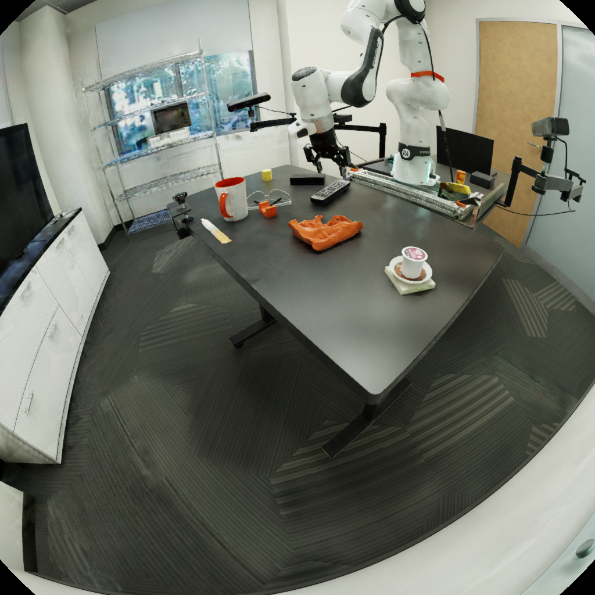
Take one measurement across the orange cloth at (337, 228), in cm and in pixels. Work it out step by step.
Real size ~ 15.8 cm
Endpoints: (297, 237), (361, 223)
Size in pixels = sqrt((361 - 297)**2 + (237 - 223)**2) = 66 px
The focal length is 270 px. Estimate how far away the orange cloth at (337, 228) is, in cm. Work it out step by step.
Depth = focal length * real size / size in pixels = 270 * 15.8 / 66 = 64.6 cm
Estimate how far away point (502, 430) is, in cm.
92.5
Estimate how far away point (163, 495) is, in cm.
84.3
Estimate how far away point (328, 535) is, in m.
0.732
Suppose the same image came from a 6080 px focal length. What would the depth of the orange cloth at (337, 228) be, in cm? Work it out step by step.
Depth = focal length * real size / size in pixels = 6080 * 15.8 / 66 = 1455.5 cm
